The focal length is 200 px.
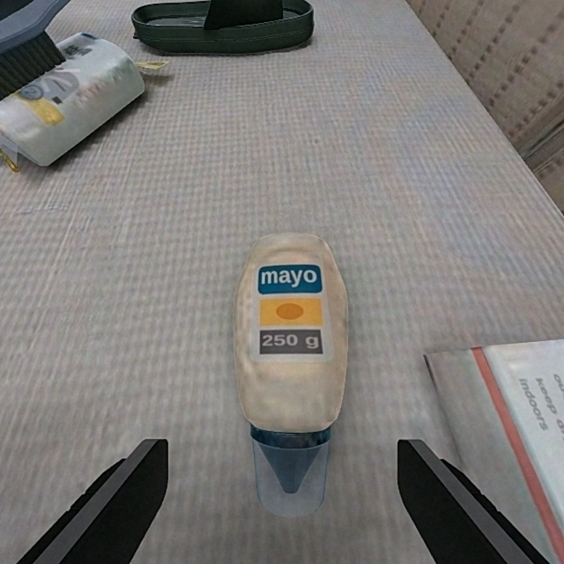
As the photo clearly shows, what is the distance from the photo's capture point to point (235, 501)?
120 mm

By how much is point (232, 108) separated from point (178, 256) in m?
0.22

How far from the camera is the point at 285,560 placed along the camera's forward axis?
0.11 m

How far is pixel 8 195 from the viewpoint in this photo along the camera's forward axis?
212 millimetres

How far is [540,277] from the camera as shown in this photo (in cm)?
17.0

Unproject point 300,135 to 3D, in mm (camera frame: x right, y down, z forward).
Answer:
(22, -177, 244)

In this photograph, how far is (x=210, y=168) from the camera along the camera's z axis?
22.5 cm

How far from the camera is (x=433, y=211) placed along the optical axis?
0.648 feet

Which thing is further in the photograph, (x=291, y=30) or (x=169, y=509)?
(x=291, y=30)

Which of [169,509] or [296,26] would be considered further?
[296,26]

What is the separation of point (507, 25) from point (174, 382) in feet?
2.03

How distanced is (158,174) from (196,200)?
6.2 centimetres

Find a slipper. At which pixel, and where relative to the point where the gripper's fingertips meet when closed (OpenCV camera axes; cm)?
(224, 20), offset (-8.2, -43.4, 20.8)

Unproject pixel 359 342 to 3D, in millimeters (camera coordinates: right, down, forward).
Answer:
(58, 45, 152)

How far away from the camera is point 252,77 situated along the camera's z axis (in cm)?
29.4

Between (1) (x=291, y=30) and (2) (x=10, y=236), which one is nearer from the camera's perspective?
(2) (x=10, y=236)

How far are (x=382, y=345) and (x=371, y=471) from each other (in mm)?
76

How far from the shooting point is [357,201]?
0.20 metres

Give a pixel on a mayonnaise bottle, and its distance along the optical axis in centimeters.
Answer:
[273, 393], 10.3 centimeters
